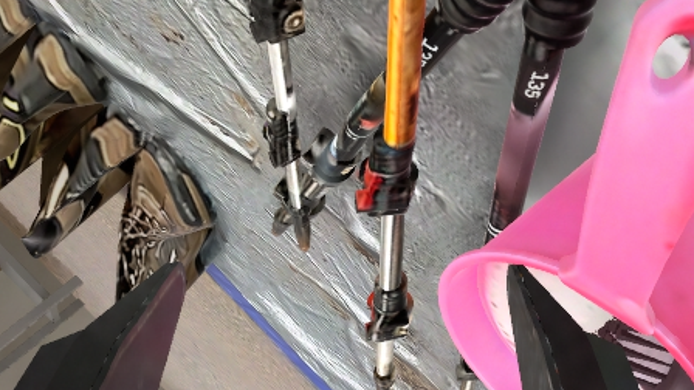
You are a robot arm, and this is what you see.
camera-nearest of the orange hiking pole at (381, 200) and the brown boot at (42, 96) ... the orange hiking pole
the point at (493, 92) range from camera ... 15.7 inches
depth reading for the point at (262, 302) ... 39.0 inches
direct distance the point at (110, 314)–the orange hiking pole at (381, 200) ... 10.8 inches
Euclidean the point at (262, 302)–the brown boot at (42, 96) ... 14.8 inches
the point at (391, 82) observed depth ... 13.6 inches
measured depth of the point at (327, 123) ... 21.7 inches
